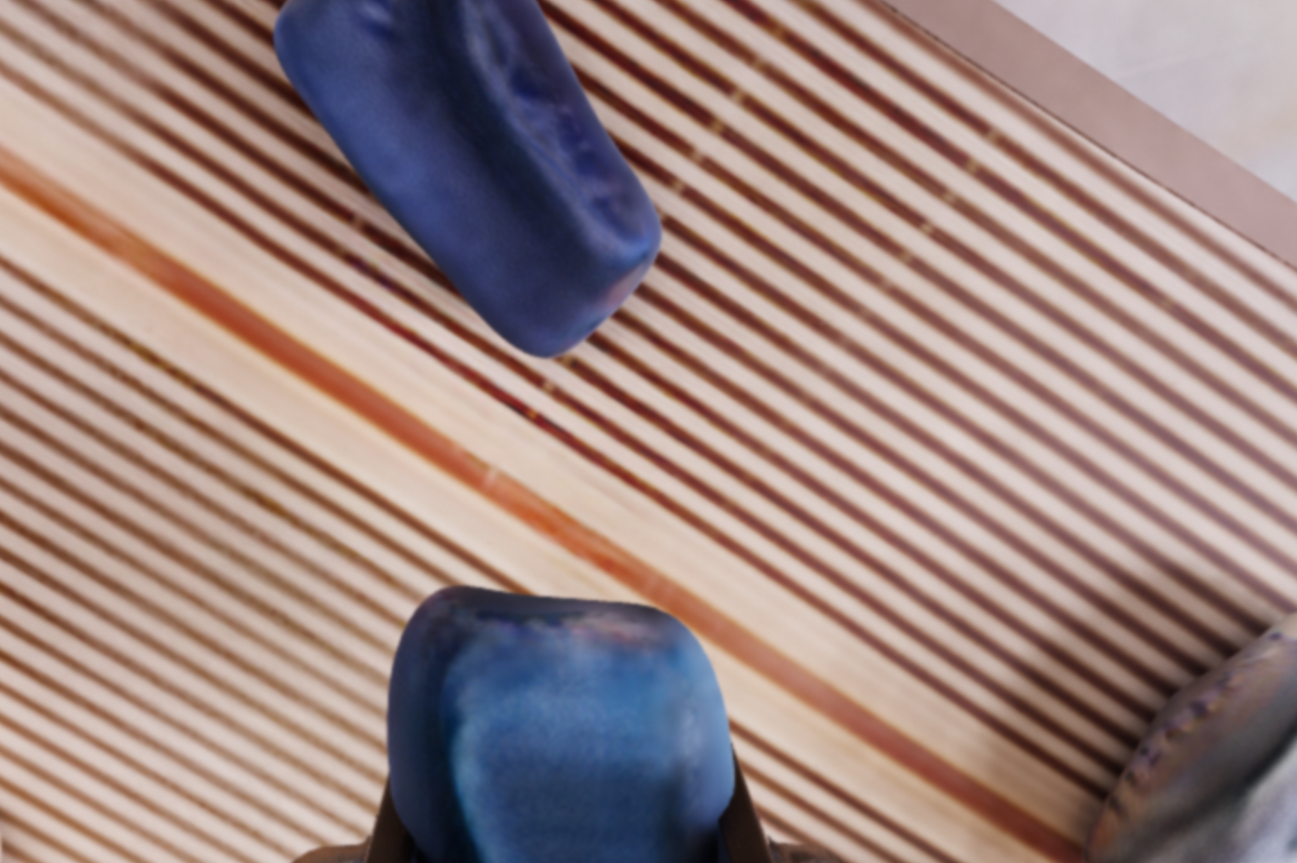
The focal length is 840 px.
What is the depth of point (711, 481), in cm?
21.1
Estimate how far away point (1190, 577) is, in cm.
21.3
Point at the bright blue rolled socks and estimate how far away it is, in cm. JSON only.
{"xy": [503, 704], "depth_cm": 11.8}
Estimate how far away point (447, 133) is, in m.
0.162
